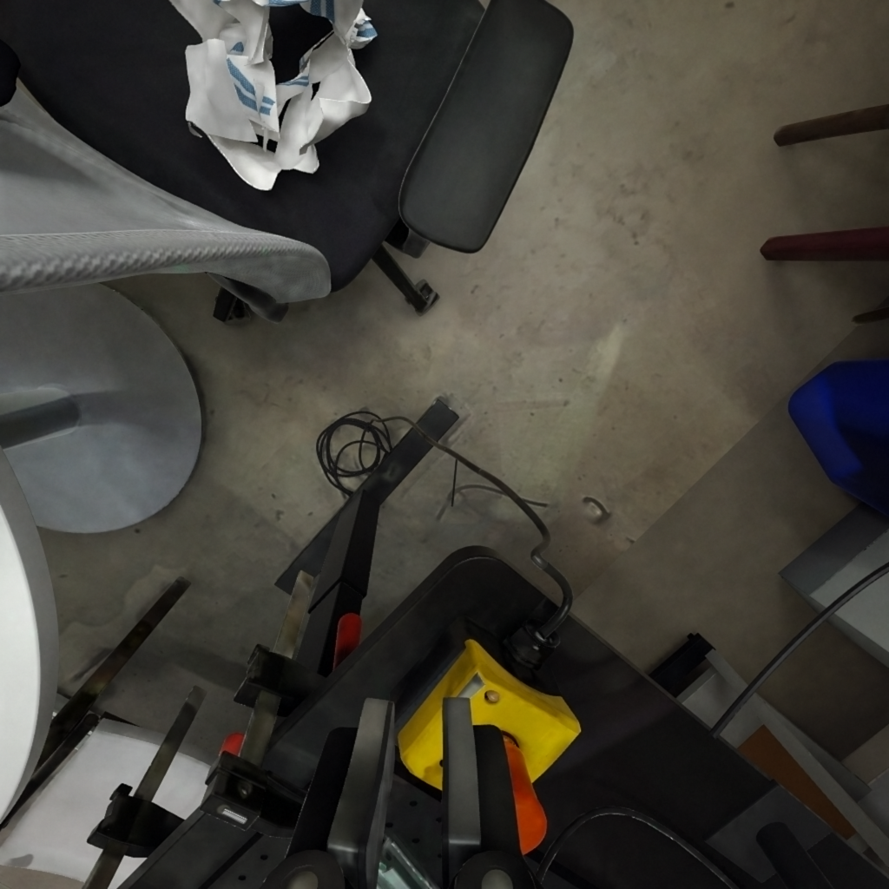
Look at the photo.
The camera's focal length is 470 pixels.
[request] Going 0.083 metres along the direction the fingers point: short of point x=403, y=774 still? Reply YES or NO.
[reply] YES
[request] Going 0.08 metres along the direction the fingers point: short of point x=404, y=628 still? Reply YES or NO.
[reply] YES
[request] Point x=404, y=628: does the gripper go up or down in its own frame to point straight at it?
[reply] down
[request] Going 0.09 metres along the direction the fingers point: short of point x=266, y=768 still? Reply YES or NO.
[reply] YES
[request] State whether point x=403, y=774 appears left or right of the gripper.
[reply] left
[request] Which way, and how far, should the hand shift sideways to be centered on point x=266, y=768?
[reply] 11.7 centimetres to the left
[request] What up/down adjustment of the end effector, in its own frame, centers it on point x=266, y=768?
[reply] 18.7 centimetres down
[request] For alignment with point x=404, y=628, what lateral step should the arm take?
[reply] 2.0 centimetres to the left
